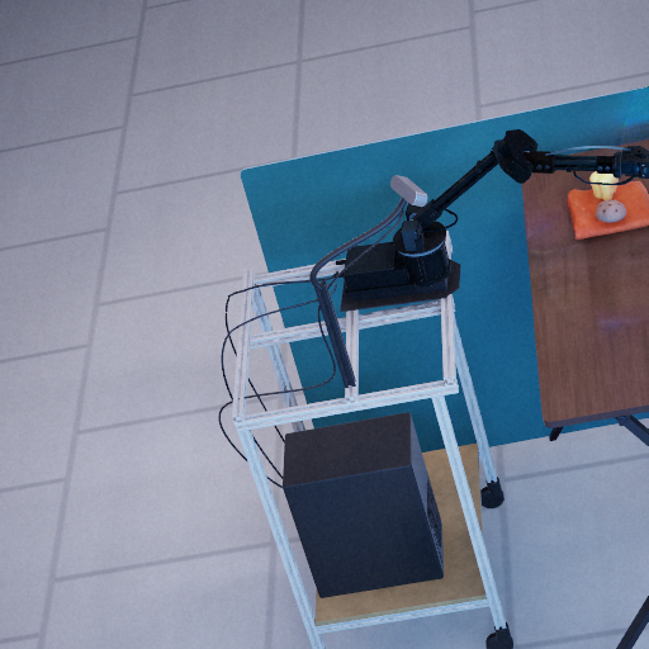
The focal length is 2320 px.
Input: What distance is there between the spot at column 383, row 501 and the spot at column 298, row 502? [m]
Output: 0.16m.
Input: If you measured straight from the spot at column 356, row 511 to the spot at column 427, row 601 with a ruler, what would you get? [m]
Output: 0.24m.
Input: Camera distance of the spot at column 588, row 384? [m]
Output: 3.99m.
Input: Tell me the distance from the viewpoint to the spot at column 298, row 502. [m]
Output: 4.38m.
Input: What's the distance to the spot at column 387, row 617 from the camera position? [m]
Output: 4.49m.
